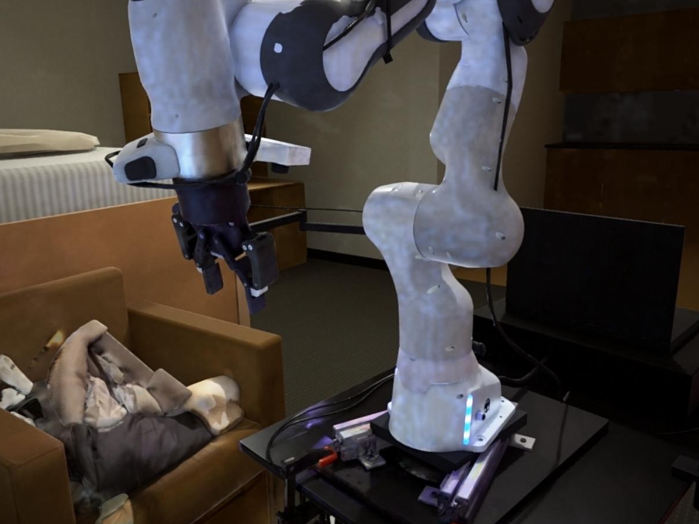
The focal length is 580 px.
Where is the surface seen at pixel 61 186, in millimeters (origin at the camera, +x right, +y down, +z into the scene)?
(-920, -242, 1828)

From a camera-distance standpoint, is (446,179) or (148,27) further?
(446,179)

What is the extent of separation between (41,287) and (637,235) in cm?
153.2

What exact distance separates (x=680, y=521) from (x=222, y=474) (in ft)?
4.85

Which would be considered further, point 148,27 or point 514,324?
point 514,324

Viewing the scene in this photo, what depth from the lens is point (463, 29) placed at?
0.82 m

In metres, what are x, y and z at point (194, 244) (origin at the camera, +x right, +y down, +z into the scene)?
(-0.188, -0.021, 0.699)

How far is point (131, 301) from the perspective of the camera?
202.7 centimetres

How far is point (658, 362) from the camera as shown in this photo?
1.10 metres

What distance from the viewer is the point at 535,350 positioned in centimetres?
126.7

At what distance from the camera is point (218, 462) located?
148.1 cm

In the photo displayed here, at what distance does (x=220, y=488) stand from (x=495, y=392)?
88.0cm

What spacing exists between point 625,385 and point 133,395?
114.8 centimetres

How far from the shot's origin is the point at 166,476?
4.538 ft

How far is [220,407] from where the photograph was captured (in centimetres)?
157.5

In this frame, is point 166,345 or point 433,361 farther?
point 166,345

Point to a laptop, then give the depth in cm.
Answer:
(599, 276), 119.7 cm

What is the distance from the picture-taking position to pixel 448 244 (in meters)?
0.77
